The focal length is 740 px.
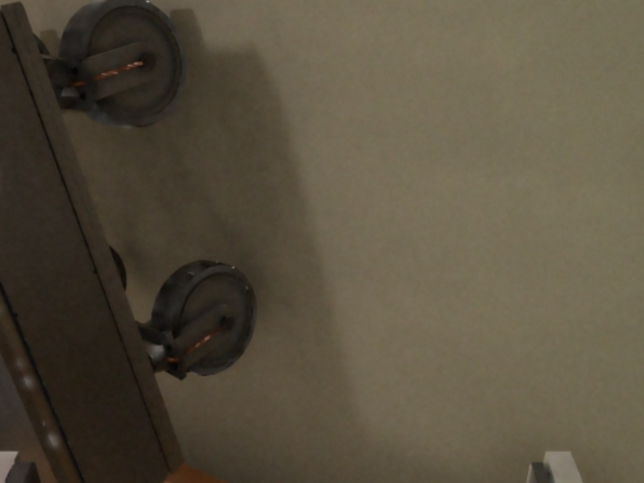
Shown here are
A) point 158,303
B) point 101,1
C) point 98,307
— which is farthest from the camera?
point 158,303

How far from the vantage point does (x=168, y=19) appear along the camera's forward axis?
34.67 inches

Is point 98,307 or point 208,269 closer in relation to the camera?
point 98,307

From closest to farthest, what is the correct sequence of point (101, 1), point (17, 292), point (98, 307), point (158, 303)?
point (17, 292)
point (98, 307)
point (101, 1)
point (158, 303)

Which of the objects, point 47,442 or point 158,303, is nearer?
point 47,442

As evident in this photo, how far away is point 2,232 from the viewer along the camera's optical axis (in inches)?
26.97

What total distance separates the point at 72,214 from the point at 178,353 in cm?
25.7

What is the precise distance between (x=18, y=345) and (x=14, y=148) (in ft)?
0.61

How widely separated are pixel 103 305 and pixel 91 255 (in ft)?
0.18

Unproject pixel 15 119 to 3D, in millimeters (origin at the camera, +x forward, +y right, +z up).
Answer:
(681, -281, 112)

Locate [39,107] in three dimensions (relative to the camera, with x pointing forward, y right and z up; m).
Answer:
(0.700, -0.267, 0.127)

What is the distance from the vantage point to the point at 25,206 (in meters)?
0.70

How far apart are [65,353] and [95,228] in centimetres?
12.8

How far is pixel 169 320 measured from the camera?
0.94 m

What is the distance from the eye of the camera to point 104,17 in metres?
0.82

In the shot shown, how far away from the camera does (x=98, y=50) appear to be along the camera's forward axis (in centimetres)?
82.4

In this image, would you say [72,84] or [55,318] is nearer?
[55,318]

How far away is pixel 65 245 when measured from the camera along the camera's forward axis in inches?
28.87

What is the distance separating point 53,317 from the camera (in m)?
0.73

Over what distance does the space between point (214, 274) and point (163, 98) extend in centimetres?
23.8

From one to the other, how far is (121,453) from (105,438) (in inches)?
1.17

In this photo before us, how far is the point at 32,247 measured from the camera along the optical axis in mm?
708

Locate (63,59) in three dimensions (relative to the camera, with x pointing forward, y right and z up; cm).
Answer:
(79.0, -27.7, 19.4)
